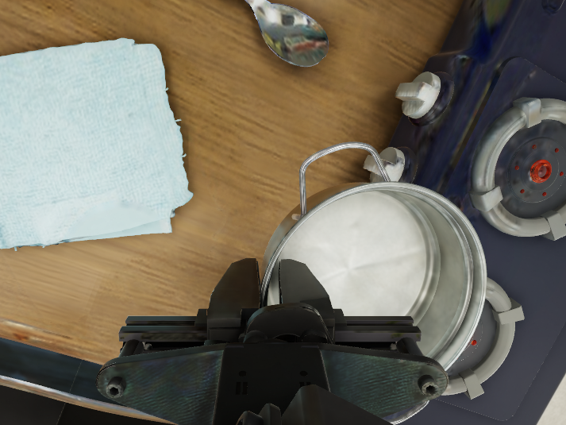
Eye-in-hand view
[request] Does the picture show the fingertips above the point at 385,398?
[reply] Yes.
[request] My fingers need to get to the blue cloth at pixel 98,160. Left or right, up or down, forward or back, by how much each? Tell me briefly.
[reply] 3.8 inches to the left, 1.8 inches up and 2.5 inches forward, relative to the hand.
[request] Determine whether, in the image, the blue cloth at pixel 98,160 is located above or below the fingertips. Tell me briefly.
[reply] In the image, the blue cloth at pixel 98,160 is above the fingertips.
